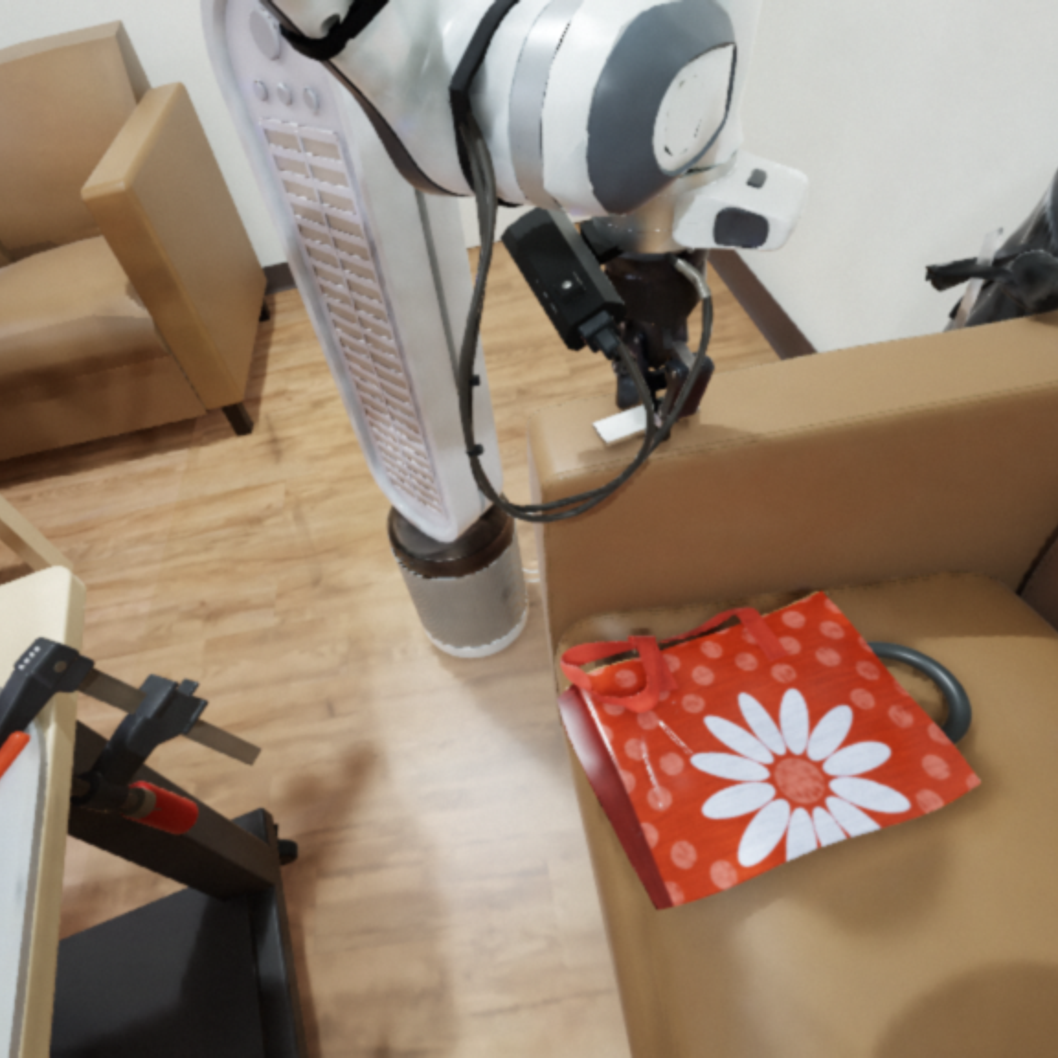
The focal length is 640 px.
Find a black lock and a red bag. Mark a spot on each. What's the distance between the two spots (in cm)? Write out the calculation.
Black lock: pixel (930, 667), depth ≈ 61.3 cm
Red bag: pixel (796, 719), depth ≈ 56.7 cm
Offset across the image ≈ 15.8 cm
Depth offset = 61.3 - 56.7 = 4.6 cm
Total distance = √(offset across the image² + depth offset²) = √(15.8² + 4.6²) = 16.5 cm
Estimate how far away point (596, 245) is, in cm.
42.8
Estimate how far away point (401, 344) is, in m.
0.726
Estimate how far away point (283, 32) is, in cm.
30.0
